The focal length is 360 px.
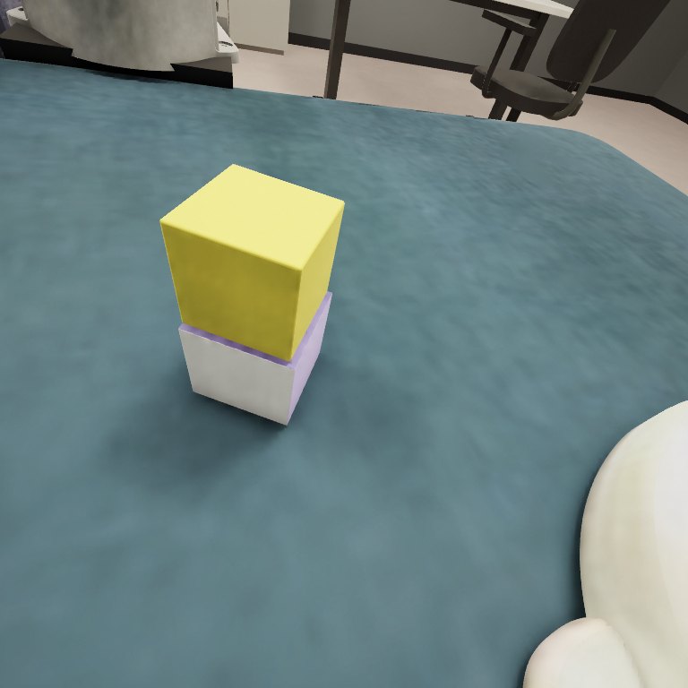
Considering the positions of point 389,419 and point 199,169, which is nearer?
point 389,419

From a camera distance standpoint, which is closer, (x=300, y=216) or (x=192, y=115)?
(x=300, y=216)

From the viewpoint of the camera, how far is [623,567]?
10.1 cm

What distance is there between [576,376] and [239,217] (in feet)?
0.555

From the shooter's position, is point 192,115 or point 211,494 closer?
point 211,494

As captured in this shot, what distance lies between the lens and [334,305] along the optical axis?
0.578ft

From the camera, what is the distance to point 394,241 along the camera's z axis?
0.726ft

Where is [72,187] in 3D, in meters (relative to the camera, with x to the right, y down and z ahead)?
(-0.146, -0.084, 0.196)

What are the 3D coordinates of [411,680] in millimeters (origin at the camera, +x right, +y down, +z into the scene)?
(17, 86, 93)

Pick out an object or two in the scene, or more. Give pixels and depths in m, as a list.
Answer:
- yellow cube (262, 232): 0.086 m
- purple cube (250, 388): 0.119 m

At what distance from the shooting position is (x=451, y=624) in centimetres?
10.2

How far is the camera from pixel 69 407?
12.1 centimetres

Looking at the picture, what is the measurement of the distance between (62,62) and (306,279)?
36.5 centimetres

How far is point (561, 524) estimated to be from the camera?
0.417ft

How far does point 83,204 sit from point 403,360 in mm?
182

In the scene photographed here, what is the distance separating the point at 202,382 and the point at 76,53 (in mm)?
336

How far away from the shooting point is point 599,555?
110 millimetres

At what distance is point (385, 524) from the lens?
0.381ft
